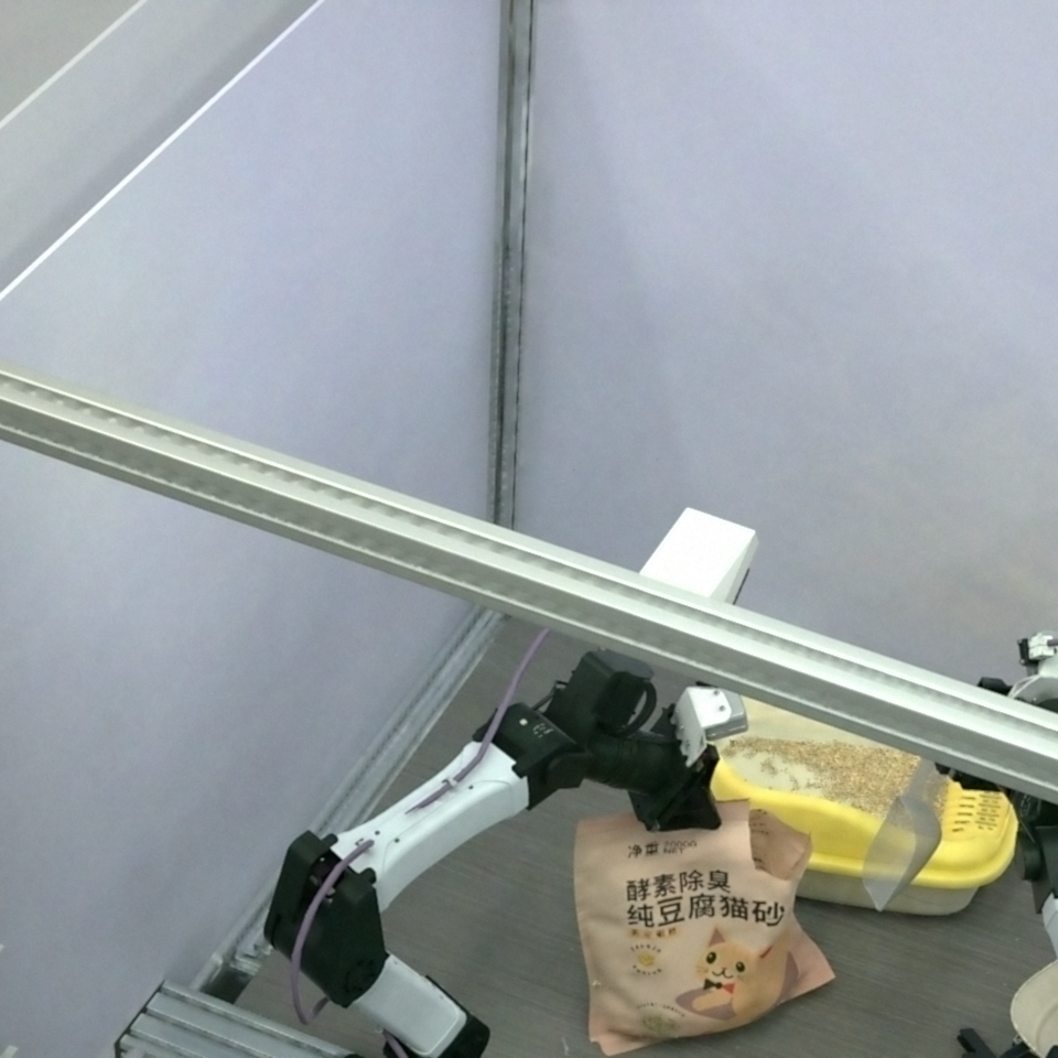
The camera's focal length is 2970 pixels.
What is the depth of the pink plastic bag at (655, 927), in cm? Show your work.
True size ~ 21.0 cm
Endpoints: (581, 939), (793, 905)
Size in pixels = sqrt((793 - 581)**2 + (939 - 905)**2) = 215 px
Distance = focal length * true size / size in pixels = 2970 * 21.0 / 215 = 290.1 cm
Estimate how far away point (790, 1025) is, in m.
2.98
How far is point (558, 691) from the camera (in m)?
2.67
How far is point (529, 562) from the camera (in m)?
2.00
